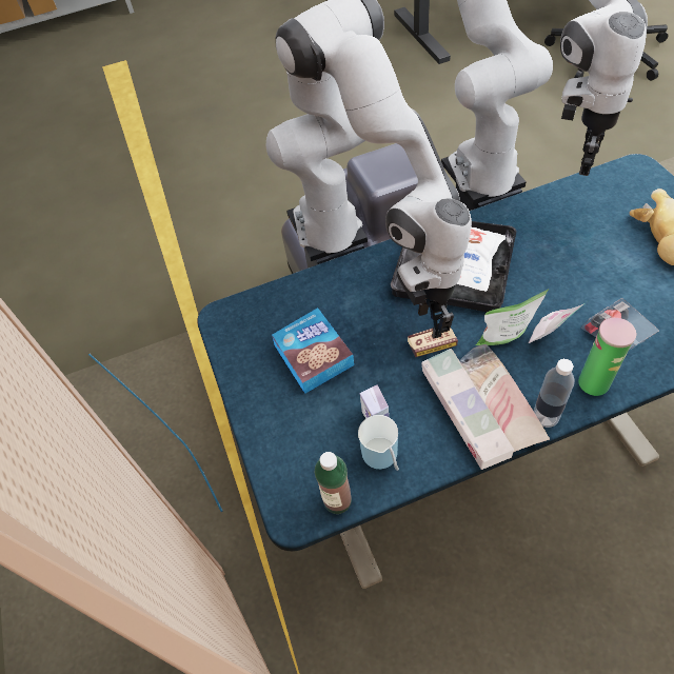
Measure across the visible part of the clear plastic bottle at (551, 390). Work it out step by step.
Real span ≈ 5.6 cm
Edge pixels: (541, 387), (568, 397)
Span in pixels = √((568 − 541)² + (397 − 387)²) = 29 px
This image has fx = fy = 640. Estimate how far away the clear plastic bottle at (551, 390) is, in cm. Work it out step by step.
Depth = focal length × real span / span in pixels = 640 × 5.6 / 29 = 123.6 cm
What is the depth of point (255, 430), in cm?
147.3
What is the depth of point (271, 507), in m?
1.36
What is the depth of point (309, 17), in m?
1.16
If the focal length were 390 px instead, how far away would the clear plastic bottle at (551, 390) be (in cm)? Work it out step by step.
Depth = focal length × real span / span in pixels = 390 × 5.6 / 29 = 75.3 cm
